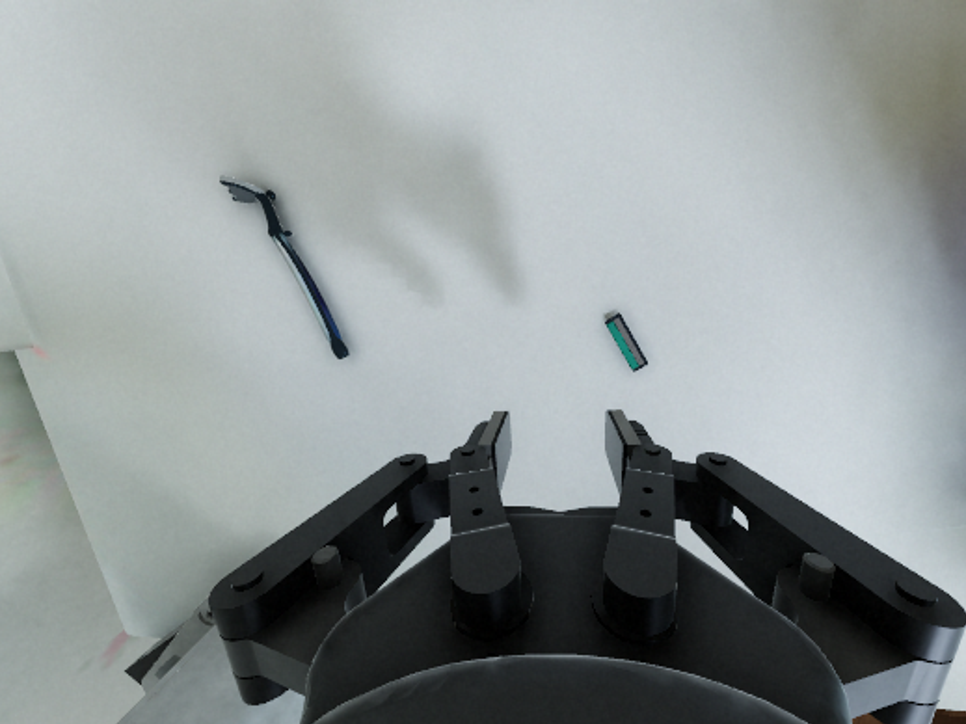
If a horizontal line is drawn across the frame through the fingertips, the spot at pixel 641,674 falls below it.
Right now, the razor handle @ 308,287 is 19.0 cm from the gripper tips.
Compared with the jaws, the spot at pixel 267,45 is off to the left.
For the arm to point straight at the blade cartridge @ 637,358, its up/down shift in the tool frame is 1.8 cm up.
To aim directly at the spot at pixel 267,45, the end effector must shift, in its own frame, up.
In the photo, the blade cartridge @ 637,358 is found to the right of the gripper.
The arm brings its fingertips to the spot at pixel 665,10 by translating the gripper 5.3 cm to the right, 20.3 cm up and 8.3 cm forward.
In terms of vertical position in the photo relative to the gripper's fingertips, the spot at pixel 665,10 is further up.
